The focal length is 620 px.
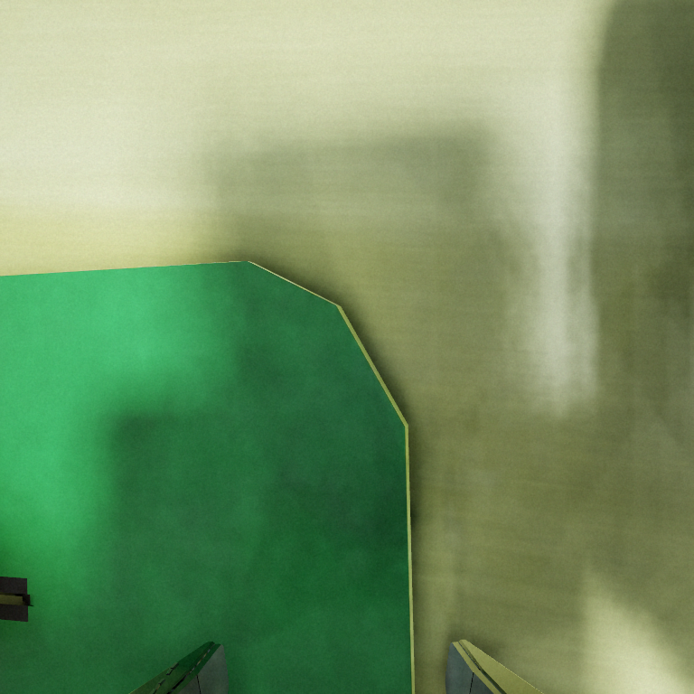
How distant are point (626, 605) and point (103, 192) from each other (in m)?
0.125

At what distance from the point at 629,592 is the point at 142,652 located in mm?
91

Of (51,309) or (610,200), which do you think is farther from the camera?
(51,309)

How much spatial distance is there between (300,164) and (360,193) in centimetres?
1.3

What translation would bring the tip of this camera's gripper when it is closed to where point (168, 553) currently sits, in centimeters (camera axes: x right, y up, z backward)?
(-3.2, 0.8, -1.5)

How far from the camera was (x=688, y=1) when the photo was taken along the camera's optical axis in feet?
0.333

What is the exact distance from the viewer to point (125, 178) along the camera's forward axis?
0.126 metres

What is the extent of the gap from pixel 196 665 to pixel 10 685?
0.214 ft

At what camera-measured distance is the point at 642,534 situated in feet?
0.341

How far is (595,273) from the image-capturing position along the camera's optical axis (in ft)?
0.345

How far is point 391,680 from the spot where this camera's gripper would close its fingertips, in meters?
0.016

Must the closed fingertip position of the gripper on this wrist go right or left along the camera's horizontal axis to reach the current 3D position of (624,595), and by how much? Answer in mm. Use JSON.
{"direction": "right", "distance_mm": 49}

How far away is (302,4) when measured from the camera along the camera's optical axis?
0.117 m

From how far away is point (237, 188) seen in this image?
120 mm

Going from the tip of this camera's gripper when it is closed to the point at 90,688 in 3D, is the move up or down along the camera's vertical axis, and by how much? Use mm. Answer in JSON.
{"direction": "down", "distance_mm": 20}

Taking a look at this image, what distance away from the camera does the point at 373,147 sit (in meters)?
0.114

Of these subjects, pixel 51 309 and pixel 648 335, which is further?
pixel 51 309

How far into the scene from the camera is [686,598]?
102 millimetres

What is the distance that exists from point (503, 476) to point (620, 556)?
2.3 cm

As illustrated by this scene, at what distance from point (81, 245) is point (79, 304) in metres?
0.014

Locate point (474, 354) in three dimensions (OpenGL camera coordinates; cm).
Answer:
(2.3, -0.1, -11.0)

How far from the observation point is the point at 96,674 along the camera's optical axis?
123 mm

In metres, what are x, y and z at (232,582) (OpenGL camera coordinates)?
(-0.022, -0.044, -0.116)

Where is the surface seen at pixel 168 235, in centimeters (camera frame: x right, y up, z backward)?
(-3.6, 2.2, -12.4)
